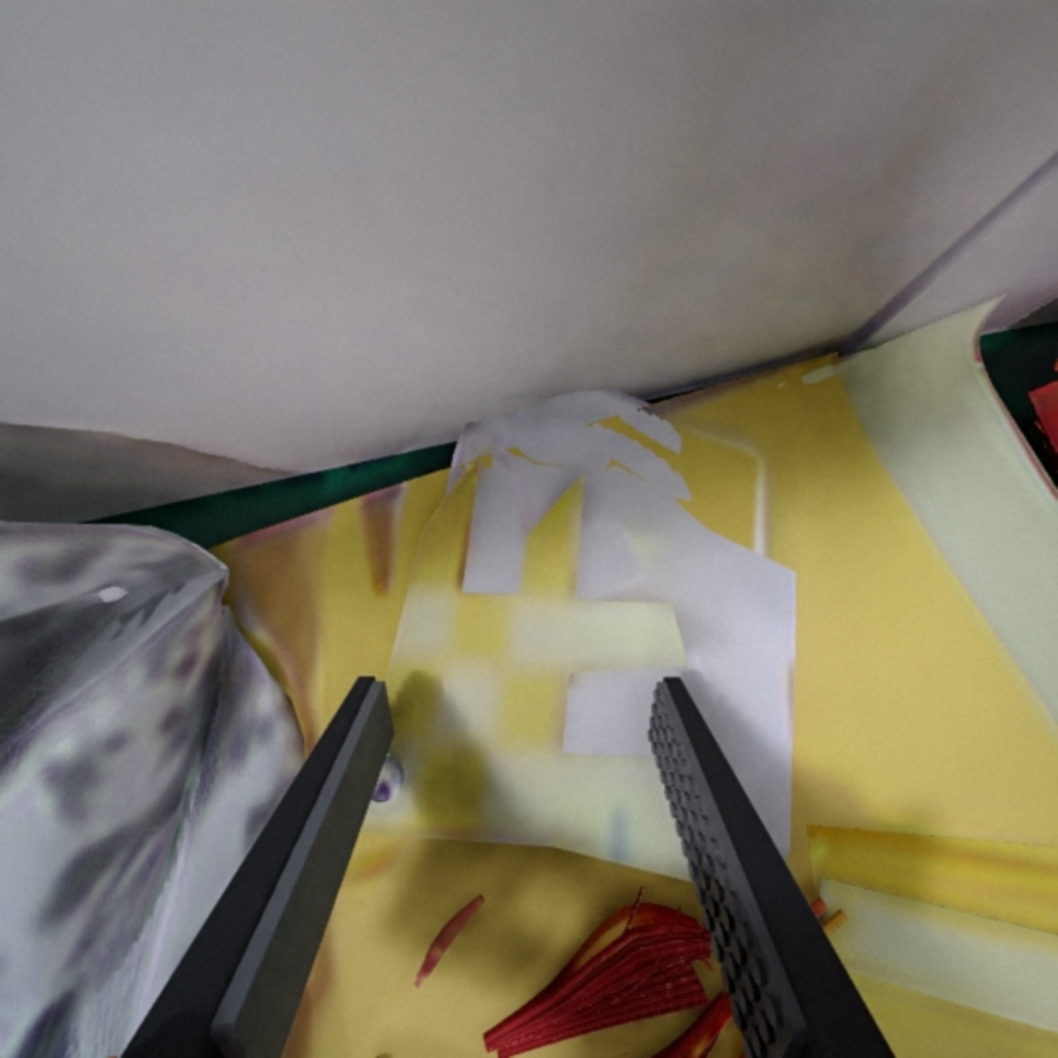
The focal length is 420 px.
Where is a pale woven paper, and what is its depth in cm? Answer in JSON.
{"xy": [505, 782], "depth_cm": 12.0}
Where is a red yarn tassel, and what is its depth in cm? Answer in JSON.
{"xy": [620, 976], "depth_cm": 10.4}
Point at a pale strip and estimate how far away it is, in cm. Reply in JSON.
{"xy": [981, 961], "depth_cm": 11.1}
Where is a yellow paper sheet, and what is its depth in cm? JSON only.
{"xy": [819, 505], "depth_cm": 15.0}
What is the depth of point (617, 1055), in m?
0.104
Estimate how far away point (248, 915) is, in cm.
6.4
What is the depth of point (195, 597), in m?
0.107
